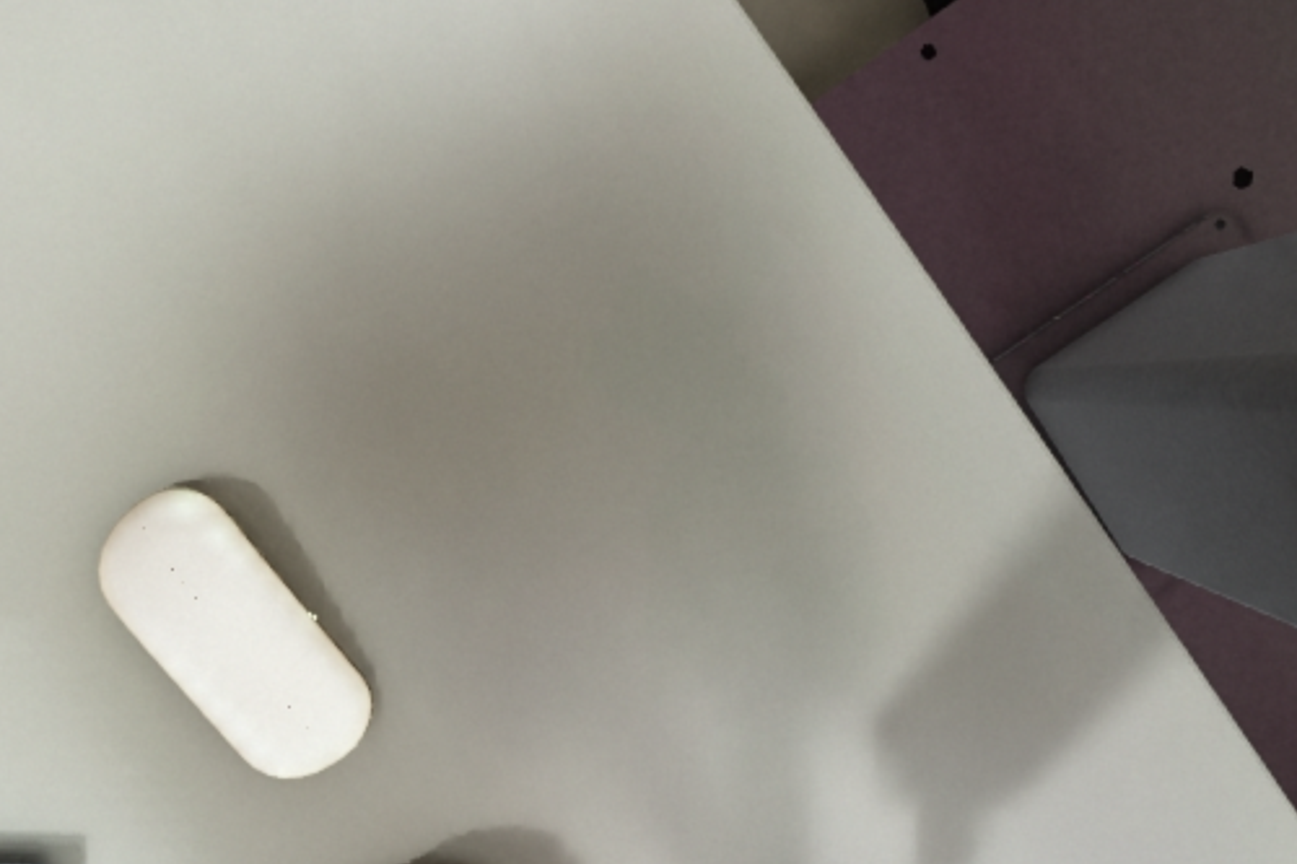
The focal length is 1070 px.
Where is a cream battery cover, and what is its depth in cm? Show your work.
Pixel: (278, 652)
Endpoints: (130, 510), (336, 762)
Apparent span = √((336 - 130)² + (762 - 510)²) = 325 px
True span ≈ 6.1 cm
Distance from the camera = focal length · true span / apparent span = 1070 · 6.1 / 325 = 20.1 cm
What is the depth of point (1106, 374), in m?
0.51
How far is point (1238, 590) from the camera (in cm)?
50.4
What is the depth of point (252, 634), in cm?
20.3
